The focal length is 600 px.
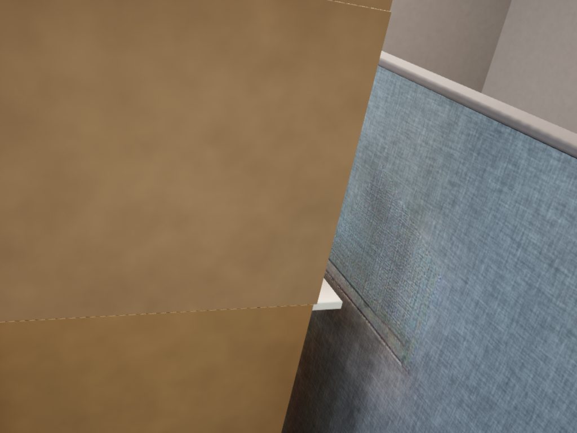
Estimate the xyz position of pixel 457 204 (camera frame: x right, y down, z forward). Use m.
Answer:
(0.172, -0.012, 0.609)

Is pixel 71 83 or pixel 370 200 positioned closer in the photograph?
pixel 71 83

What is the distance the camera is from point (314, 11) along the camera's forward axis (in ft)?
1.616

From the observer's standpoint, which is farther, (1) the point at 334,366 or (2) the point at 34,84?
(1) the point at 334,366

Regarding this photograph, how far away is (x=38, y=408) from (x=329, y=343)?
1.340ft

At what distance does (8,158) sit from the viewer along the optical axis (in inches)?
17.82

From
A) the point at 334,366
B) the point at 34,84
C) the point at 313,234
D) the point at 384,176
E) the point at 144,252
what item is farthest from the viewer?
the point at 334,366

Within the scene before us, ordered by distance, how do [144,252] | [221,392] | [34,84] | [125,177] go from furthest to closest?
1. [221,392]
2. [144,252]
3. [125,177]
4. [34,84]

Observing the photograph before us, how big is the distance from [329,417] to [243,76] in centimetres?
53.7

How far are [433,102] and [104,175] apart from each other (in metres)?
0.355

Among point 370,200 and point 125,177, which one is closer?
point 125,177

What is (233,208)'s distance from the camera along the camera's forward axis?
1.792 ft

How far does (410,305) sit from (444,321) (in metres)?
0.059

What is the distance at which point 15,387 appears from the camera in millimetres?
543

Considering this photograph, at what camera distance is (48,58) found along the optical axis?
433mm

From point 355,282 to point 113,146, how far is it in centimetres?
40.7

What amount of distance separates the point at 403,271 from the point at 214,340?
0.760 ft

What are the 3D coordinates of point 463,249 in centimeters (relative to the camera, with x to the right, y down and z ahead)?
(17.5, 3.3, 60.1)

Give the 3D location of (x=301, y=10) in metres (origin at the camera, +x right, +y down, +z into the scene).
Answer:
(0.010, -0.167, 0.488)

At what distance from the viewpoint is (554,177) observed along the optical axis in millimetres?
502

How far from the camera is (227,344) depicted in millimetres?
615

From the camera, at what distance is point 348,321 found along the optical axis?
0.801 meters

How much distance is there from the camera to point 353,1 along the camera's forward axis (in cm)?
50.5
